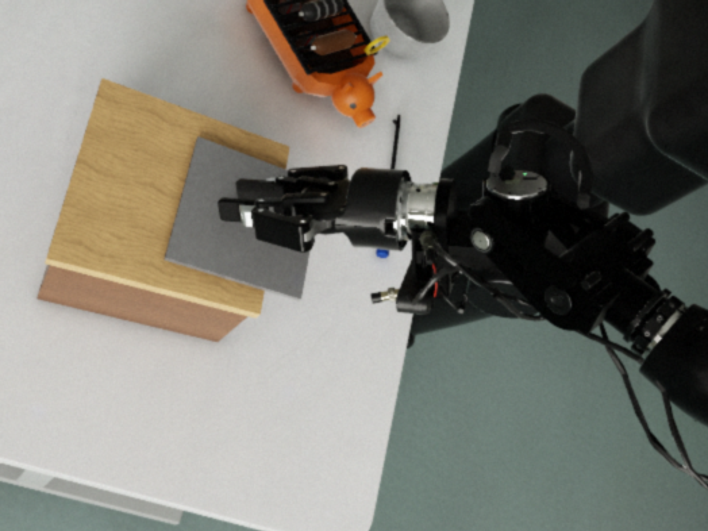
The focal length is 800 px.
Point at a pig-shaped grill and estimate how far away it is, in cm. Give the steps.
Pixel: (357, 91)
Endpoints: (246, 3), (379, 79)
Size in the image = √((379 − 246)² + (79 − 3)²) = 153 px
Real size ≈ 20.1 cm
Depth = focal length × real size / size in the image = 800 × 20.1 / 153 = 105.1 cm
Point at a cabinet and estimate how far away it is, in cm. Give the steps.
Pixel: (126, 137)
Endpoints: (141, 324), (204, 114)
Size in the image = √((204 − 141)² + (324 − 114)²) = 219 px
Real size ≈ 23.0 cm
Depth = focal length × real size / size in the image = 800 × 23.0 / 219 = 84.0 cm
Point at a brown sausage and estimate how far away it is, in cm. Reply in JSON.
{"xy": [326, 43], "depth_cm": 100.9}
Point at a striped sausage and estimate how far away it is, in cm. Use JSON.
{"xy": [335, 6], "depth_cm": 104.0}
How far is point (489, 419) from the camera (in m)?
1.959
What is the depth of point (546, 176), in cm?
116.5
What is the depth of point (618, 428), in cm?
216.9
